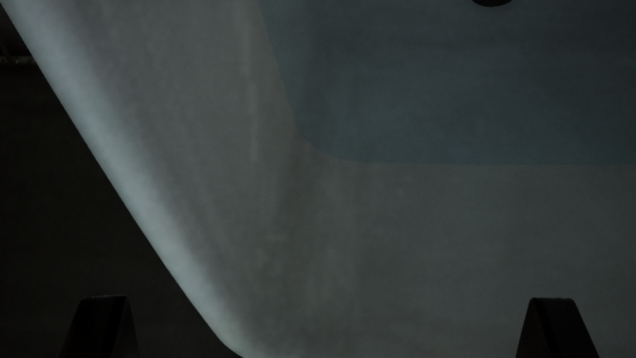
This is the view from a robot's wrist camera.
If I wanted my jaws lined up with pixel [608, 296], how far would I slide sideways? Answer in cm. No need to be exact.
Answer:
right 13
Give me the side offset to pixel [402, 353], measured from the fingertips. Answer in cm. No need to be exact.
Answer:
right 3
Looking at the gripper, is pixel [162, 352] off to its left or its right?
Answer:
left
From the tips of the fingers, how far forward along the approach axis is pixel [162, 352]? Answer in cm. No need to be exact.
Answer:
15
Robot self-check: advance 5 cm in gripper direction; still short of pixel [402, 353]?
Answer:
yes
